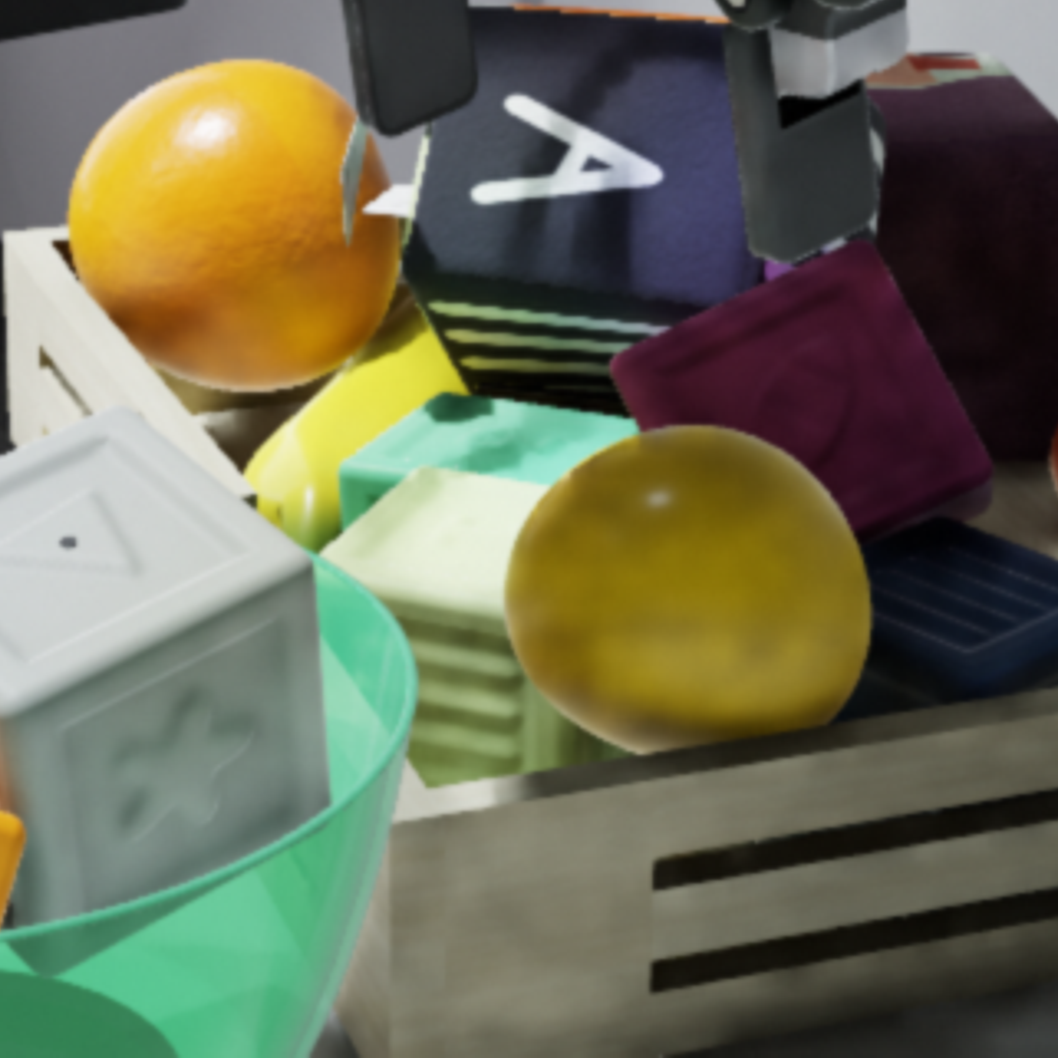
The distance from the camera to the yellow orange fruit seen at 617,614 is 56.1 centimeters.
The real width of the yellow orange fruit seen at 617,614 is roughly 5.9 centimeters.
